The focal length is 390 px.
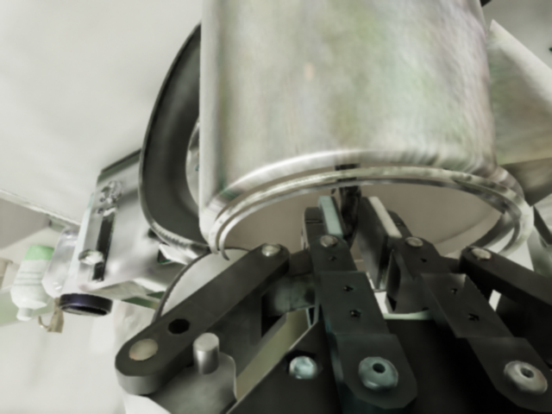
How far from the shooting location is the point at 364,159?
100 millimetres

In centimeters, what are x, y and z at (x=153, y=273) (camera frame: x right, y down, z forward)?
(-12.8, 7.0, 40.6)

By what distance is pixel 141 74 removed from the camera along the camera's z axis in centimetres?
40.2

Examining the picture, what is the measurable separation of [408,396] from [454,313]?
30 mm

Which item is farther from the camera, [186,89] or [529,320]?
[186,89]

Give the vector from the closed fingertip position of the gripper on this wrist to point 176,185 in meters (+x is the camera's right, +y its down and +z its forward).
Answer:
(-0.091, -0.018, 0.074)

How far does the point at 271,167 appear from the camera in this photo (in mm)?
106

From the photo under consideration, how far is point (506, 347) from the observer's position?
0.242 feet

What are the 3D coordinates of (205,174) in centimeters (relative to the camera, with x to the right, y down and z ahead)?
(-2.4, -1.1, 13.2)

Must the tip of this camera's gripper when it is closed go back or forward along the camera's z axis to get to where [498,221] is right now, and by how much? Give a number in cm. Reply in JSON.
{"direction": "back", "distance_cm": 2.9}

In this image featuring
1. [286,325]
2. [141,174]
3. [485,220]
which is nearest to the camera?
[485,220]

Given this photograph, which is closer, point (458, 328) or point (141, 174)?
point (458, 328)

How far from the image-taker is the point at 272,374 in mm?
76

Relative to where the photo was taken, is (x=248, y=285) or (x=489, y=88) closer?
(x=248, y=285)

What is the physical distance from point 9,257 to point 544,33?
1050 mm

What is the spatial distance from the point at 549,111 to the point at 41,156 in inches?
23.08

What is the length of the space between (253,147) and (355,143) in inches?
1.18

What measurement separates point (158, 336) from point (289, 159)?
0.176 feet

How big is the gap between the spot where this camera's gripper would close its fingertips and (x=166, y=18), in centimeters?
27.6

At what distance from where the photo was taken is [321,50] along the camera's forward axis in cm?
11.3

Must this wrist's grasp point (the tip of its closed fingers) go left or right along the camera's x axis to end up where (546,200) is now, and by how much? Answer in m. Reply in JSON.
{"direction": "right", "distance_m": 0.255}

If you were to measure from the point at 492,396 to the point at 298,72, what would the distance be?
90 mm

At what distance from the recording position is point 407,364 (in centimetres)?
6.9

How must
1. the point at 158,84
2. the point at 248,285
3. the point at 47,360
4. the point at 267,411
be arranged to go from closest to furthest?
1. the point at 267,411
2. the point at 248,285
3. the point at 158,84
4. the point at 47,360

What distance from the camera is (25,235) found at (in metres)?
0.80

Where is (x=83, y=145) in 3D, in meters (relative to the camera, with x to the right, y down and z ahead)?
(-0.254, -0.081, 0.511)

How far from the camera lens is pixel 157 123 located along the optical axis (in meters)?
0.27
